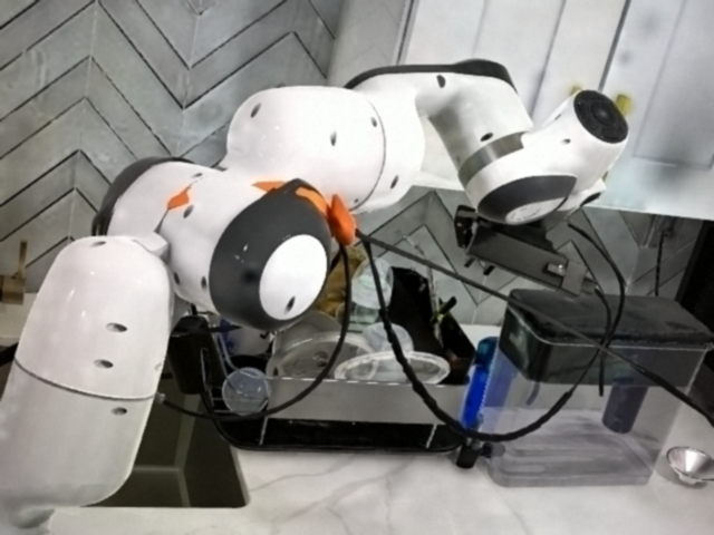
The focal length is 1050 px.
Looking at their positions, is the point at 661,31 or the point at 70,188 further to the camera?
the point at 70,188

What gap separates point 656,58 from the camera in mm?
1457

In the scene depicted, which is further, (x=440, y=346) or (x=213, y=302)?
(x=440, y=346)

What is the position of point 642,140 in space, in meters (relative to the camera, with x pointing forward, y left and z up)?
(1.514, -0.411, 0.183)

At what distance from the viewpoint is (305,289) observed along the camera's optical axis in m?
0.794

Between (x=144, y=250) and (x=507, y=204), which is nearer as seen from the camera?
(x=144, y=250)

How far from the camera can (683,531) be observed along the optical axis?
1.488 m

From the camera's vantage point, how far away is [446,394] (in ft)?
4.791

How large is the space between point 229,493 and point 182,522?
0.177 metres

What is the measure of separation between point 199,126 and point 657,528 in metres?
0.917

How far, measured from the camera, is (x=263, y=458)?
1.427 metres

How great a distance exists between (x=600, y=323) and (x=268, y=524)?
0.521 meters

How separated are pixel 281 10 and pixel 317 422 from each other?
2.077 ft

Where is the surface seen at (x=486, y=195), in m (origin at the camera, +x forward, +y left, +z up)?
(1.087, -0.135, 0.075)

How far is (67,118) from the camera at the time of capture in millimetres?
1606

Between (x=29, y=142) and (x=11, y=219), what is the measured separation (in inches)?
5.16

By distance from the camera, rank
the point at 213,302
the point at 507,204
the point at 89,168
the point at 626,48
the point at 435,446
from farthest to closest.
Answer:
the point at 89,168
the point at 435,446
the point at 626,48
the point at 507,204
the point at 213,302

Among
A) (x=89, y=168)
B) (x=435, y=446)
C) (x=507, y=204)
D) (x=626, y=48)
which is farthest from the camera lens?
(x=89, y=168)

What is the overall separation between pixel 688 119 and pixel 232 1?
0.700m

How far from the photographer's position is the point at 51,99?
1587 mm

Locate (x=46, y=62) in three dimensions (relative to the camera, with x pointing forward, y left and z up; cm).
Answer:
(156.1, 46.2, 30.5)

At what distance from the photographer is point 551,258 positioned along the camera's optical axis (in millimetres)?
1210

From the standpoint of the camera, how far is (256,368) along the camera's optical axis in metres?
1.473
